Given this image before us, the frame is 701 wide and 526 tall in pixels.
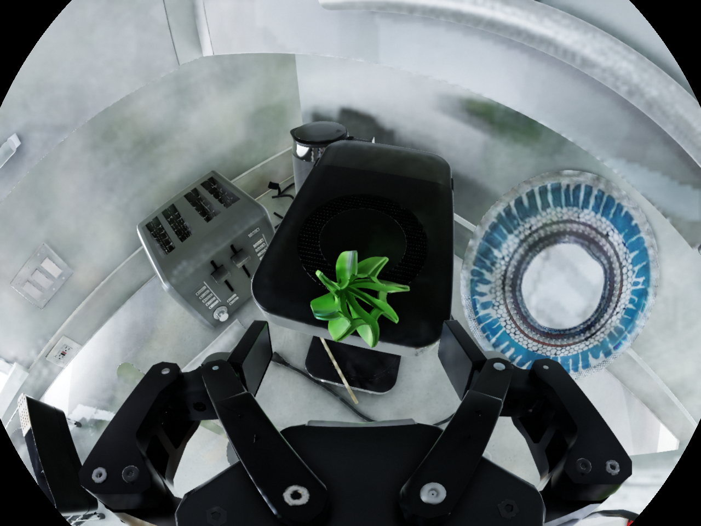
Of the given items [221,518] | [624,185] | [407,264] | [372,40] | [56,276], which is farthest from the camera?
[56,276]

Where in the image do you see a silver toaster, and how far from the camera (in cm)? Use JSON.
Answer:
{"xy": [197, 239], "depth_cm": 43.0}

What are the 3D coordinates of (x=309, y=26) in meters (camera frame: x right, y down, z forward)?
(-0.025, -0.142, 0.112)

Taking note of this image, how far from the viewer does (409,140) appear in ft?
1.791

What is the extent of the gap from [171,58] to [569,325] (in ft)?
2.412

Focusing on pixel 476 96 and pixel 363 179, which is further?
pixel 476 96

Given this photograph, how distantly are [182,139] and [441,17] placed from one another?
25.74 inches

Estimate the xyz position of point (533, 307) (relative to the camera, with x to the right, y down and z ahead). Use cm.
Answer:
(35.6, 8.6, 42.3)

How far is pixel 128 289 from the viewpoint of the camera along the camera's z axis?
558 millimetres

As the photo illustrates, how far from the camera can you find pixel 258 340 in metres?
0.107

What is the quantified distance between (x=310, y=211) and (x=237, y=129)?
0.528m

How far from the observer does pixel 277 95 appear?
0.619m

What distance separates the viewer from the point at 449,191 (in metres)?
0.279

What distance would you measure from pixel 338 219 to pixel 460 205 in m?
0.422

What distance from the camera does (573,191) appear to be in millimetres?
330

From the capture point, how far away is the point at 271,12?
0.116 metres

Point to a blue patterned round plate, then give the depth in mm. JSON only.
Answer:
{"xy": [568, 259], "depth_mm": 363}

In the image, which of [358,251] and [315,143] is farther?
[315,143]

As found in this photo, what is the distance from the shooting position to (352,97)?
56.2 cm

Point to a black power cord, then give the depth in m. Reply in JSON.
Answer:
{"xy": [283, 361], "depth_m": 0.477}
